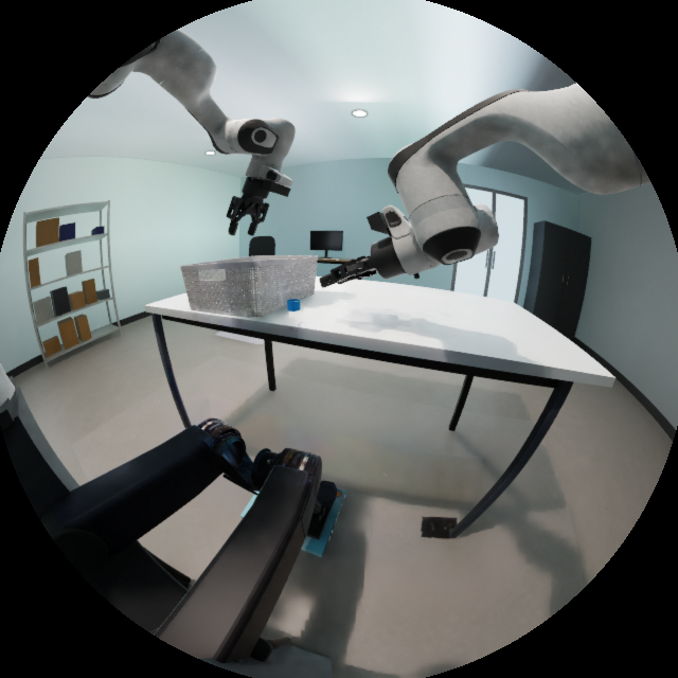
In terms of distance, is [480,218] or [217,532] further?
[217,532]

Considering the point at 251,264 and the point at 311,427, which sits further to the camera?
the point at 311,427

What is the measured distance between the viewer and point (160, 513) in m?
0.289

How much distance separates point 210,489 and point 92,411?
3.998 ft

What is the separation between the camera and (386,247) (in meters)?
0.392

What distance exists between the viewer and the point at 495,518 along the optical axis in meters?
0.653

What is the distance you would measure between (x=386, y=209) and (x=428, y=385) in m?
1.537

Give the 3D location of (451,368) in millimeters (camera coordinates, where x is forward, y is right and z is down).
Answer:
(438, 223, 57)

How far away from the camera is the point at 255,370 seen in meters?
1.792

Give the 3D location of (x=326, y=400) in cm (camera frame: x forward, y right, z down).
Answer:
(148.1, -7.7, 39.0)

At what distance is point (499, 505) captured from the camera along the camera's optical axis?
0.706 meters

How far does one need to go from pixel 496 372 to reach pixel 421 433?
926 mm

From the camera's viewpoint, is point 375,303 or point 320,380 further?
point 320,380

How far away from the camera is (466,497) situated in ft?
2.584

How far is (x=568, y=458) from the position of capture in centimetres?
83.0

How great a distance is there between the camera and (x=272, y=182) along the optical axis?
0.475 m

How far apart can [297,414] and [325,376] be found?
0.476 metres

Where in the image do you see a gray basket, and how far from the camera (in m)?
[279, 283], 0.560 m
